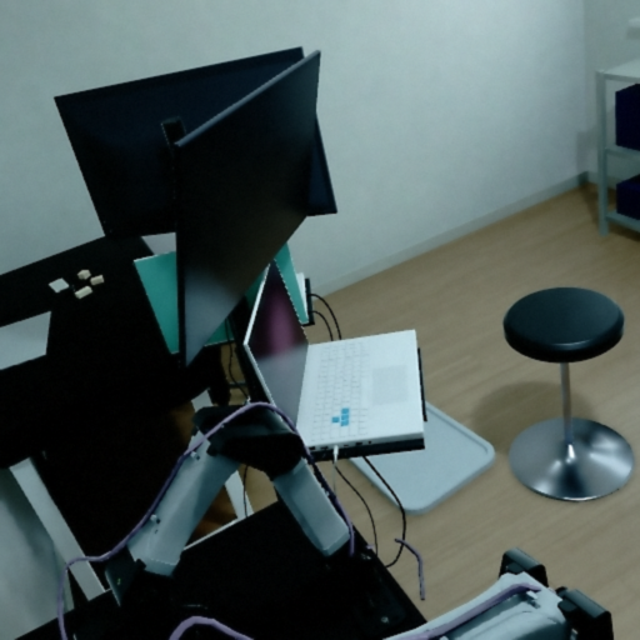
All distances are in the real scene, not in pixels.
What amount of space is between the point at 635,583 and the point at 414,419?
0.983 m

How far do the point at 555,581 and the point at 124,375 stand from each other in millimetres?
1301

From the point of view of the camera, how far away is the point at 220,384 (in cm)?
204.4

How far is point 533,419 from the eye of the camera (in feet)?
8.179

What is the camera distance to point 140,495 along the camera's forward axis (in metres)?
2.611

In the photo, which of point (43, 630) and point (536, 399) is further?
point (536, 399)

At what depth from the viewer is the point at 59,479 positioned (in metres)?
2.800

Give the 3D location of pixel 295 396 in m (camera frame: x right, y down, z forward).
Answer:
(-0.050, 0.157, 1.445)

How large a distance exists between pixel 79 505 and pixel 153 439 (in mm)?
387

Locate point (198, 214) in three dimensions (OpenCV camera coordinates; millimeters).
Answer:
(-171, -148, 996)

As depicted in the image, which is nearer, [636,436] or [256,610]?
[256,610]

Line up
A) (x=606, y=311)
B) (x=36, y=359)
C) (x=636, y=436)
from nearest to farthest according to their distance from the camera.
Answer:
(x=606, y=311) → (x=36, y=359) → (x=636, y=436)

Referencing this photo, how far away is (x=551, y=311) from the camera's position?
203.5 centimetres

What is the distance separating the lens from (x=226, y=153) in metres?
1.045

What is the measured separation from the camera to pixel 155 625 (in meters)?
0.935

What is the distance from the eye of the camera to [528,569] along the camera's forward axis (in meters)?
0.593

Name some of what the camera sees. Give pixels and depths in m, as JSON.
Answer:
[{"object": "laptop", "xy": [378, 403], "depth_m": 1.413}, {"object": "stool", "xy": [585, 460], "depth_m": 2.226}, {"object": "white rectangular sheet", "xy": [35, 329], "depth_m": 2.286}]

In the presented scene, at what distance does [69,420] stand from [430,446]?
1.212 metres
